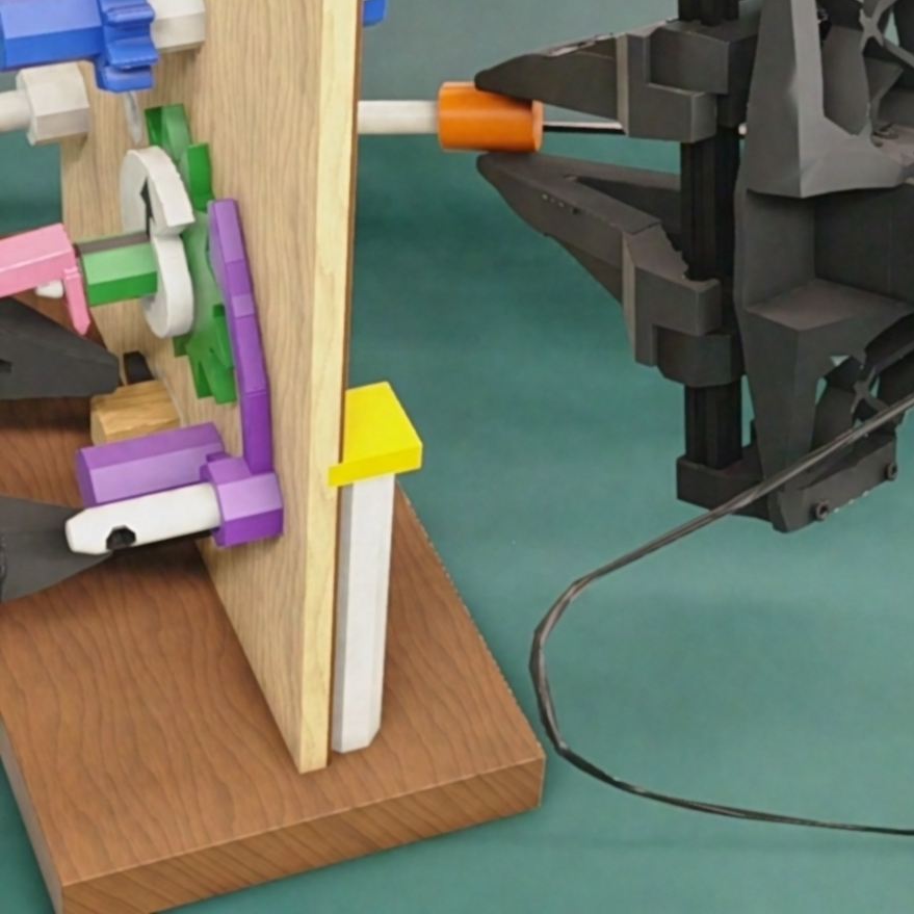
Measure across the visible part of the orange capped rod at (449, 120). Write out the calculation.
Physical size ≈ 1.7 cm
Opposite edges: (449, 83), (449, 151)
Size in pixels = 151 - 83 = 68 px
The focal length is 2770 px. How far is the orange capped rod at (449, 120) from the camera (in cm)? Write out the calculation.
Depth = focal length · physical size / size in pixels = 2770 · 1.7 / 68 = 69.2 cm
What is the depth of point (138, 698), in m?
0.674
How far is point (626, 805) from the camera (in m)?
0.686
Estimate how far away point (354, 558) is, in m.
0.623
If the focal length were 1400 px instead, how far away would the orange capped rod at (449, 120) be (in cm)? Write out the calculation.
Depth = focal length · physical size / size in pixels = 1400 · 1.7 / 68 = 35.0 cm
